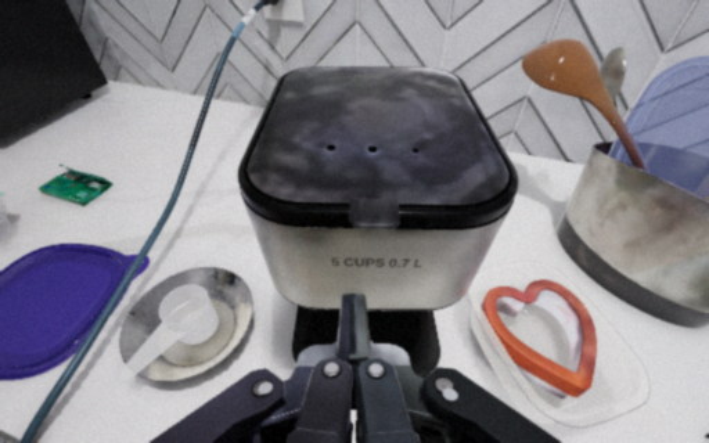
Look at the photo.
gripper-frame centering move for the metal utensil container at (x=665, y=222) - 30.2 cm to the right / 3.3 cm down
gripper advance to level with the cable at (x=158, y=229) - 26.7 cm
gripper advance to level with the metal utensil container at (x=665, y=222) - 18.9 cm
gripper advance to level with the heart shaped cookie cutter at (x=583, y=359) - 11.2 cm
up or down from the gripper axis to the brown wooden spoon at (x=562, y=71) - up
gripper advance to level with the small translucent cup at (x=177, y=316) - 19.5 cm
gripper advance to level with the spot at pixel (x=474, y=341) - 18.2 cm
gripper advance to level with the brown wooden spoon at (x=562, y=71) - 27.8 cm
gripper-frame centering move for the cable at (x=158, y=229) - 24.0 cm to the left / 7.3 cm down
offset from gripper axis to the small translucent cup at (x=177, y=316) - 19.6 cm to the left / 14.8 cm down
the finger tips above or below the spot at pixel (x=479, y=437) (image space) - above
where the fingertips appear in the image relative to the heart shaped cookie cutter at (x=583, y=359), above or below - above
